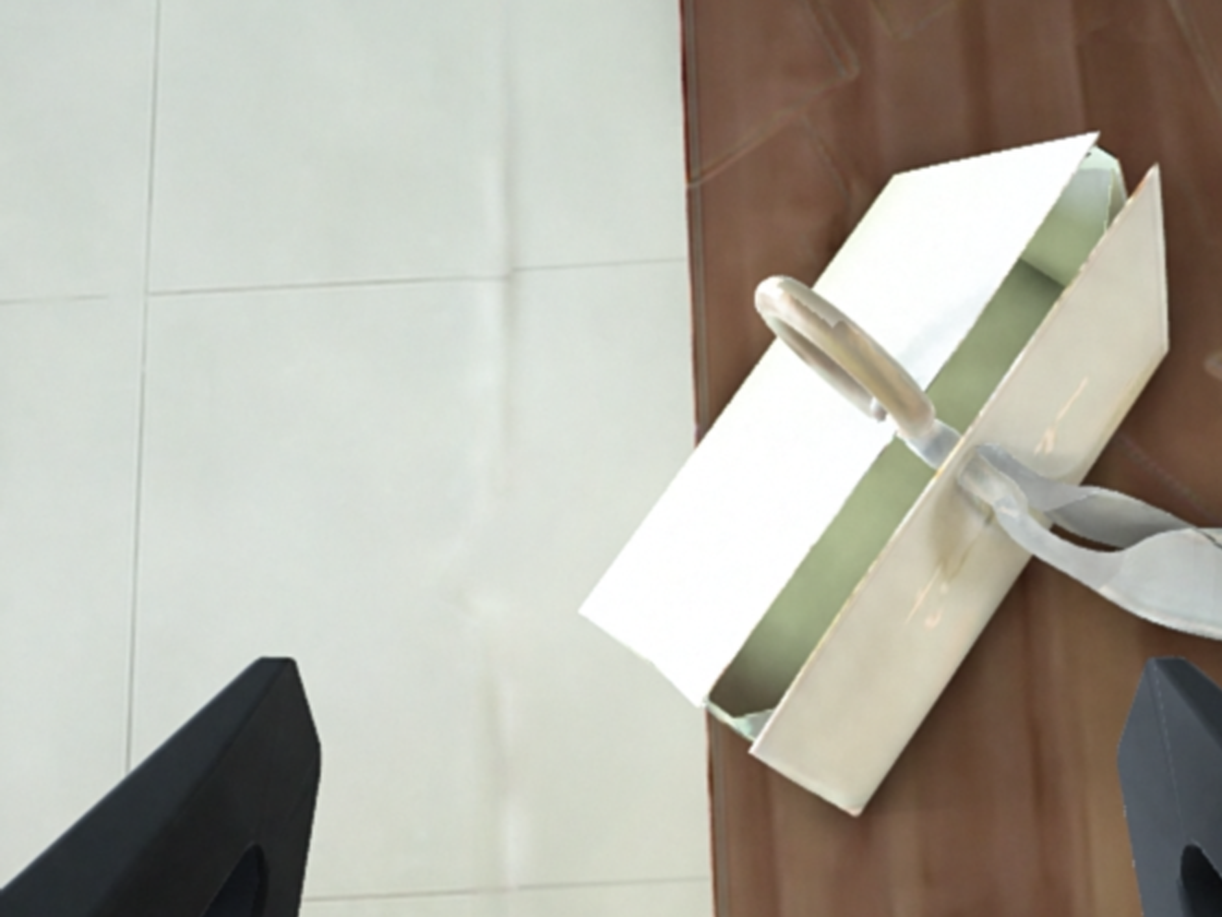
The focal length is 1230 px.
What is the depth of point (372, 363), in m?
1.22
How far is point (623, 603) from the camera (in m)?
0.26
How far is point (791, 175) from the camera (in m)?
0.30
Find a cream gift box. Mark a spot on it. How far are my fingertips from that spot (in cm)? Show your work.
Where the fingertips would meet: at (720, 704), depth ~ 10.8 cm
Cream gift box: at (817, 568), depth ~ 27.8 cm
Forward = object depth - fingertip depth = 27.8 - 10.8 = 17.0 cm
Right of the fingertips ~ 2.5 cm
Down from the fingertips ~ 0.6 cm
Straight-line distance = sqrt(forward**2 + right**2 + down**2) = sqrt(17.0**2 + 2.5**2 + 0.6**2) = 17.2 cm
